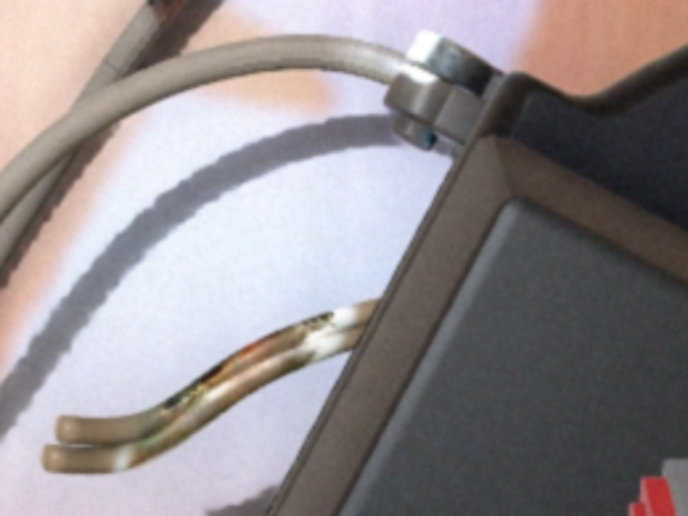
Given the spot at pixel (498, 482) and the beige-grey cord at (104, 107), return the one farther from the camera.
=> The beige-grey cord at (104, 107)
Of the spot at pixel (363, 181) and the spot at pixel (337, 329), which one is farther from the camera?
=> The spot at pixel (363, 181)
Which of the spot at pixel (244, 107) and the spot at pixel (427, 363) is at the greater distance from the camera?
=> The spot at pixel (244, 107)
Tell me how far into the scene the spot at pixel (86, 186) sits, measured from the camera.
=> Approximately 18.1 inches
Estimate depth: the spot at pixel (297, 54).
=> Approximately 15.9 inches
